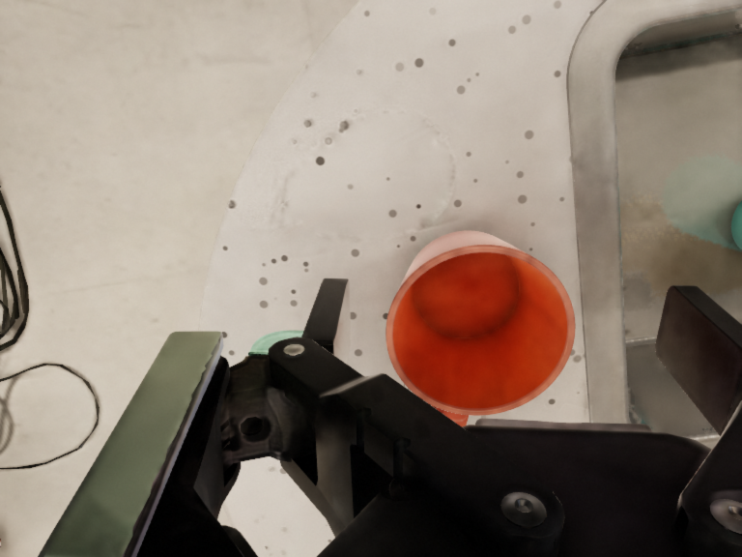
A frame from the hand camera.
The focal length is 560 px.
> What is the distance that the fingertips are from the red-orange cup at 501,354? Report lengths in millimetres. Tell me briefly.
About 44 millimeters straight-line.
> Which way should you move, and how far in each direction, so you point directly at the surface at 669,391? Report lengths in millimetres. Tell me briefly.
I'd say 94 millimeters right and 80 millimeters down.
> How far must the end effector travel sideways and vertically to aim directly at the surface at 725,89? Report lengths in millimetres. Tell me briefly.
111 millimeters right and 46 millimeters up to line up with the surface at 725,89.
> Does the surface at 610,311 sit on the left-hand side of the gripper in this picture? True or false?
False
> Question for the scene: gripper goes 68 millimeters ahead in its facing direction — is the surface at 725,89 still beyond it? True or false?
True
> In the camera's picture, would you move the gripper up or down to point at the surface at 610,311? Tell me briefly.
Nudge it down.
